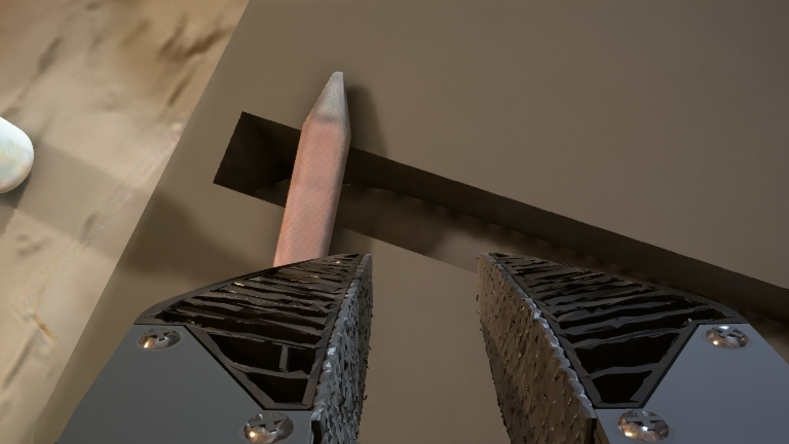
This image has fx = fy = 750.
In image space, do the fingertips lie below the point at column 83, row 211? yes
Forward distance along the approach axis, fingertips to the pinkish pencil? ~10.4 cm
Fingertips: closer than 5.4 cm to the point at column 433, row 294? no
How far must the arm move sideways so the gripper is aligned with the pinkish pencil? left by 3.1 cm
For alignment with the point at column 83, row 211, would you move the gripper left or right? left
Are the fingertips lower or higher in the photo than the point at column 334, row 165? lower
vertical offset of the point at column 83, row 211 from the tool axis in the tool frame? down by 4.2 cm
